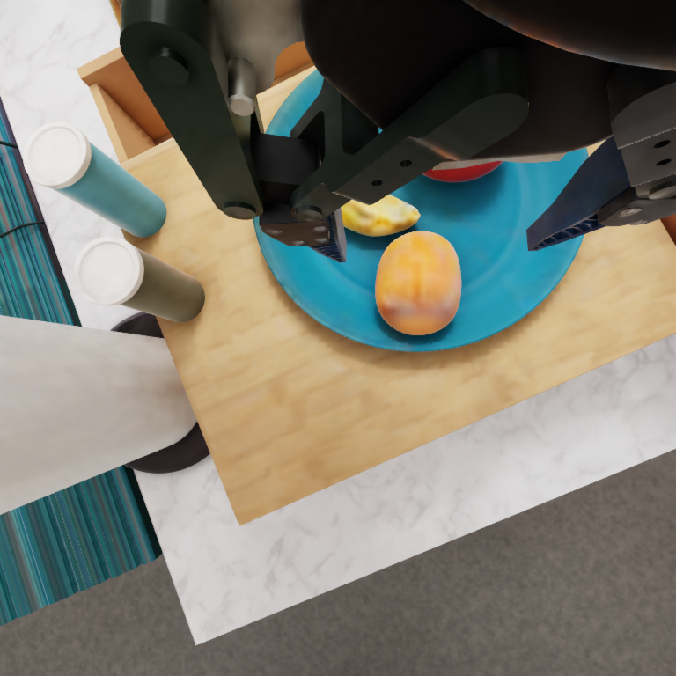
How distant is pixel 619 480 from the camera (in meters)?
1.158

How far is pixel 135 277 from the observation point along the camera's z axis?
0.201 meters

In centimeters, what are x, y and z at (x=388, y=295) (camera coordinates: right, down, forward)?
(3.4, -2.9, 23.1)

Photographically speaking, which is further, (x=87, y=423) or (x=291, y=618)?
(x=291, y=618)

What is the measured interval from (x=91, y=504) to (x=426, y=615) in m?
1.225

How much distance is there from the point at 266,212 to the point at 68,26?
65.2 cm

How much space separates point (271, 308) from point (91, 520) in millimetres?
404

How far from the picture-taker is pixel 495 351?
26.3cm

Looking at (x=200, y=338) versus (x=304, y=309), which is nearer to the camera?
(x=304, y=309)

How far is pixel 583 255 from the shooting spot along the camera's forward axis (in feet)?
0.864

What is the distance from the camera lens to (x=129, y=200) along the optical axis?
255 mm

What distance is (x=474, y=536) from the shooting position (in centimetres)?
118.4

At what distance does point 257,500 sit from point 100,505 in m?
0.303

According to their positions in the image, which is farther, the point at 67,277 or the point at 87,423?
the point at 67,277

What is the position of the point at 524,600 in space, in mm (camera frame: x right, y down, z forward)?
(633, 893, 1155)

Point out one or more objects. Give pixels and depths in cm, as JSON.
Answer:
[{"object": "blue shaker", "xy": [116, 197], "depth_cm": 24.4}, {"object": "brown pepper shaker", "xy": [172, 286], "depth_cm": 23.9}, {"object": "orange fruit", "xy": [401, 282], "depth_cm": 22.4}]

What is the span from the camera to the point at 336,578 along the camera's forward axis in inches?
15.43

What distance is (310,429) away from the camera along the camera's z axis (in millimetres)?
271
